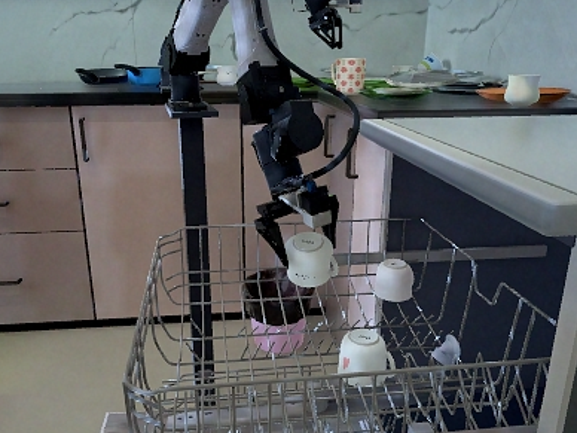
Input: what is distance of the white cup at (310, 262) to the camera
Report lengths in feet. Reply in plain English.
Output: The white cup at (310, 262) sits about 2.5ft away.
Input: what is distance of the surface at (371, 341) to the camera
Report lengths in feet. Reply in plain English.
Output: The surface at (371, 341) sits about 2.4ft away.
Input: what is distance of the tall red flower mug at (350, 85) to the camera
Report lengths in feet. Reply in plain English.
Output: The tall red flower mug at (350, 85) sits about 4.6ft away.
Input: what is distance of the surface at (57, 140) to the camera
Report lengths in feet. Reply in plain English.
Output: The surface at (57, 140) sits about 5.1ft away.
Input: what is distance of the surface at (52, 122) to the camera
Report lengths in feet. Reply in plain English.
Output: The surface at (52, 122) sits about 5.1ft away.
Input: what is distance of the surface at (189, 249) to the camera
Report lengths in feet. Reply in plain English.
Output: The surface at (189, 249) sits about 3.9ft away.
